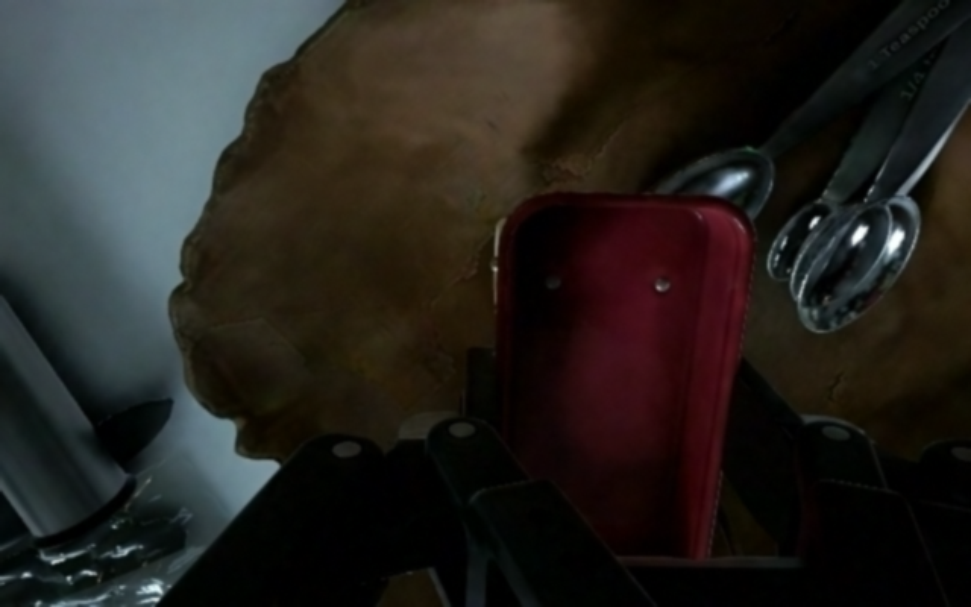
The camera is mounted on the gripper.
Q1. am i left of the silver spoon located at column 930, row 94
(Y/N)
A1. Y.

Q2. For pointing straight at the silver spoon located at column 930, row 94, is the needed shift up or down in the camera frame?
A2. Up.

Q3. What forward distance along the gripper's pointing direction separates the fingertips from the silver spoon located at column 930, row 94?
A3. 1.3 cm.

